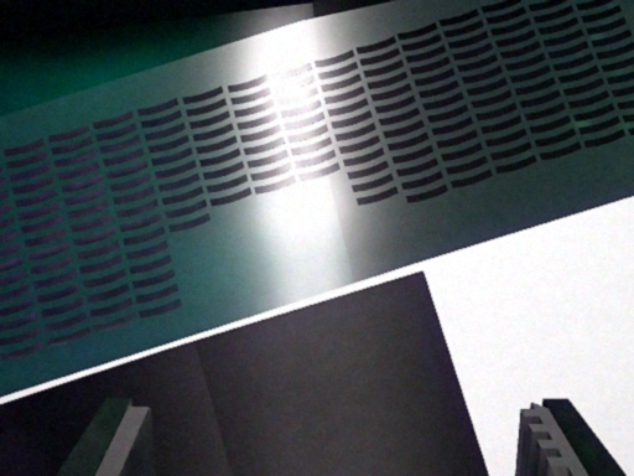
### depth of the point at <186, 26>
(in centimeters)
29.1 cm

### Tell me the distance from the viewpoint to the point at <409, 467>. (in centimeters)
25.4 cm

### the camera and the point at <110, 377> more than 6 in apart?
yes

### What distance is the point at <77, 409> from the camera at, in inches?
10.3 in

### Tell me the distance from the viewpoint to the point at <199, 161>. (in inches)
10.9 in

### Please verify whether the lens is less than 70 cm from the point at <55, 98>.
yes

